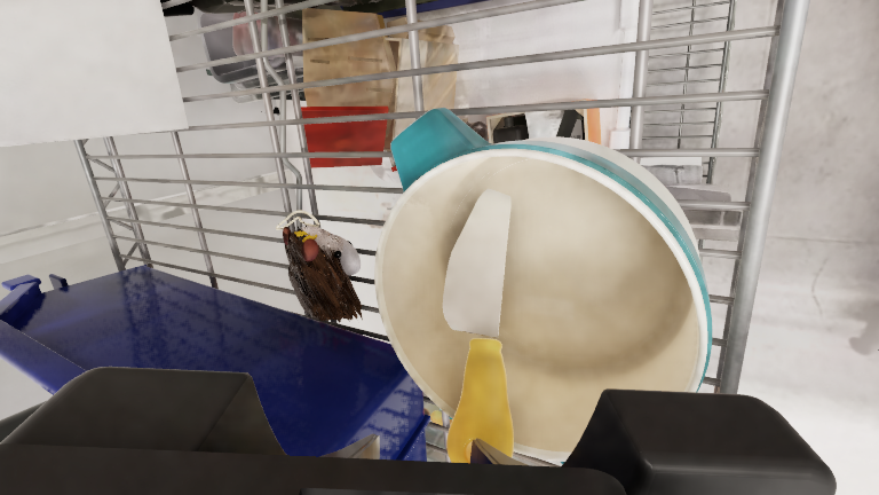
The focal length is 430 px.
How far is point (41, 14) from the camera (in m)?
0.236
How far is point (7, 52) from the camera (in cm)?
22.6
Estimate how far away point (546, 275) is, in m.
0.208
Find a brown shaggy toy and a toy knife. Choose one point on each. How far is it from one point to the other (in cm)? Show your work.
Brown shaggy toy: at (326, 288), depth ≈ 24.6 cm
Toy knife: at (474, 299), depth ≈ 19.3 cm
Gap in the image plane ≈ 8.0 cm
Depth gap = 24.6 - 19.3 = 5.3 cm
Straight-line distance = sqrt(gap in the image plane^2 + depth gap^2) = sqrt(8.0^2 + 5.3^2) = 9.6 cm
